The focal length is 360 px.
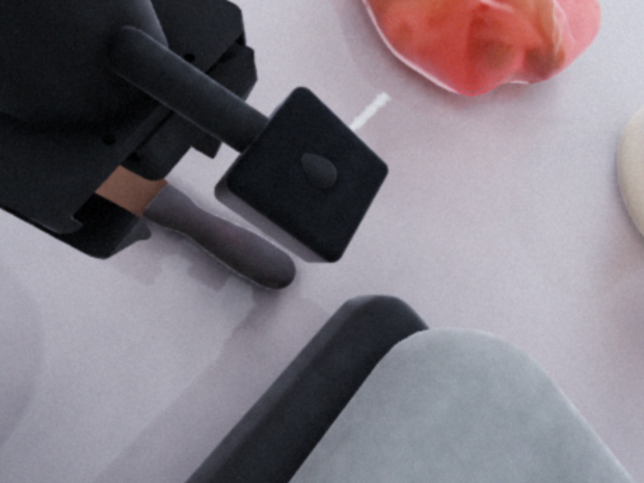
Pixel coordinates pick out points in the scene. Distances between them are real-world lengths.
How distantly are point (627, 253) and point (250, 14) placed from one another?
0.568 m

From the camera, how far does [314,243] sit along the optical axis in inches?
4.31

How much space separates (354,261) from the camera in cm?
31.7

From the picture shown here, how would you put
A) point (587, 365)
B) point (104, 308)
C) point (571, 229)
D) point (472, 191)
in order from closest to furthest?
point (104, 308), point (472, 191), point (587, 365), point (571, 229)

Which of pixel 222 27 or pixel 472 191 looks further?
pixel 472 191

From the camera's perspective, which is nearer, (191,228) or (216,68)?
(216,68)

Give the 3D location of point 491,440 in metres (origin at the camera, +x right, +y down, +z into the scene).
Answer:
(0.054, 0.062, 0.107)

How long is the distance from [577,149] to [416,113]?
27.5cm

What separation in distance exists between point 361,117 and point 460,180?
129mm

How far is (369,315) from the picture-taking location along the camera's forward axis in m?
0.198

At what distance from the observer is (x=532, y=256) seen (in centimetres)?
39.8

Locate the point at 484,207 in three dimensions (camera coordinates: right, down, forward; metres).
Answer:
(0.184, -0.039, 0.382)

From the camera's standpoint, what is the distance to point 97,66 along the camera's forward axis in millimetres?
106

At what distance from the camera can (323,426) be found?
17.1cm

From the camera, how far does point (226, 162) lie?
0.958 feet

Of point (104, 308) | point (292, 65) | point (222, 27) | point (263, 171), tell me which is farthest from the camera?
point (292, 65)

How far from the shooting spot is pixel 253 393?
273 millimetres

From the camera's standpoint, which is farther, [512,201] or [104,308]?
[512,201]

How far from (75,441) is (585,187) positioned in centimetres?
58.9

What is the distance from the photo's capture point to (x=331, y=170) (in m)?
0.111

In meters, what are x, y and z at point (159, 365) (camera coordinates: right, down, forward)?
(-0.106, 0.082, 0.257)

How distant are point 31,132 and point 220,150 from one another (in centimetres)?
17.6

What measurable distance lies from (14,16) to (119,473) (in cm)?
25.3
